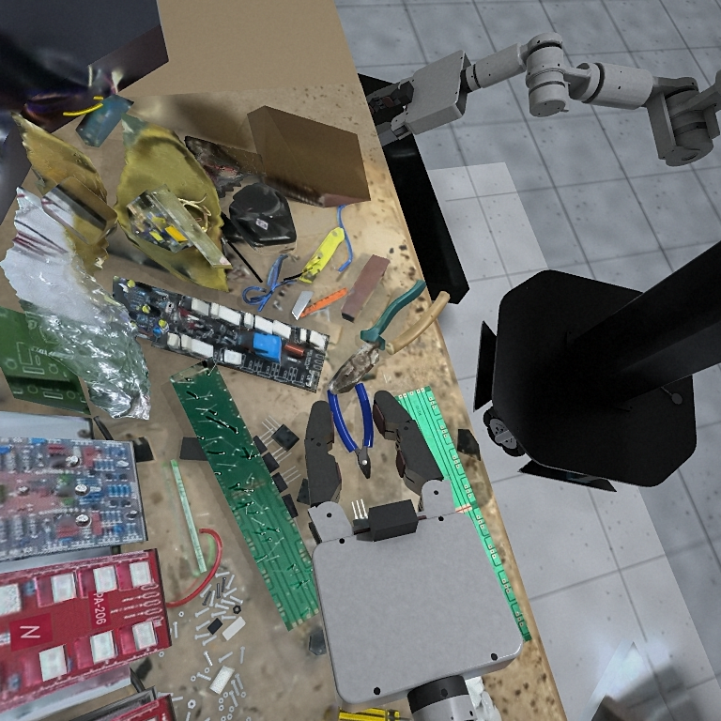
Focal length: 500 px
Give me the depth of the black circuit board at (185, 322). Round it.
Roughly 60 cm
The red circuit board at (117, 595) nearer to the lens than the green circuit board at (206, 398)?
Yes
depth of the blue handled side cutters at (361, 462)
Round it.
Roughly 58 cm
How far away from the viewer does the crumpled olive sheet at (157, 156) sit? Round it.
Roughly 61 cm
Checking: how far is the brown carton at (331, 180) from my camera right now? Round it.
Roughly 63 cm
